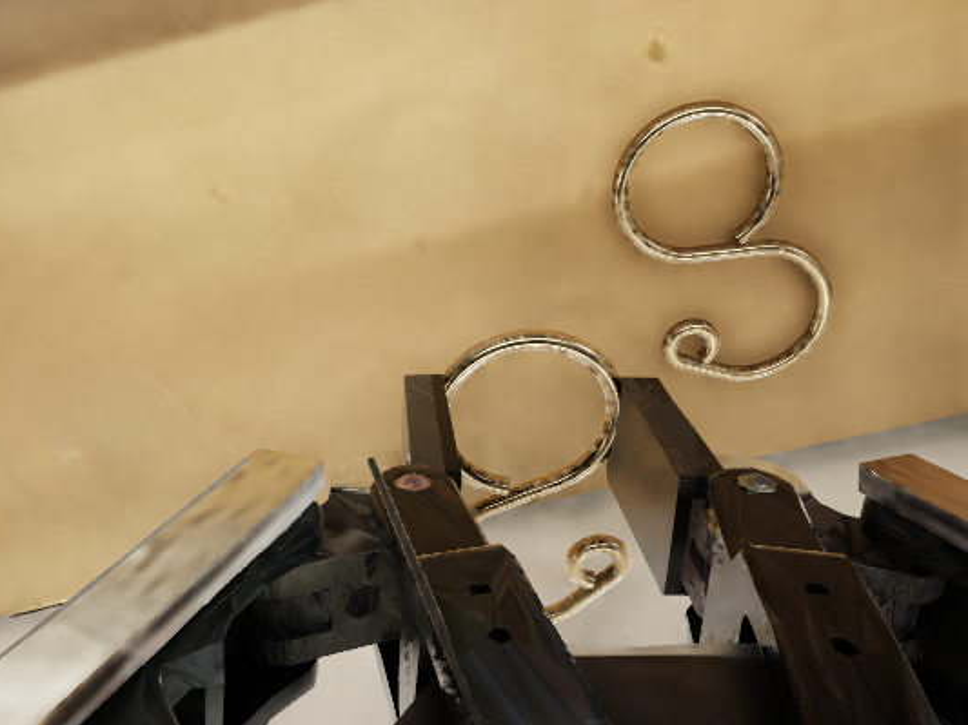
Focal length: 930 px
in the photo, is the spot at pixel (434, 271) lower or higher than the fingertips higher
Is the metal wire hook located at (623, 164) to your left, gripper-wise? no
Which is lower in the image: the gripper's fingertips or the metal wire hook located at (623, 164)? the gripper's fingertips
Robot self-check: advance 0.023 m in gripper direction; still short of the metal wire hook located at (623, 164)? yes
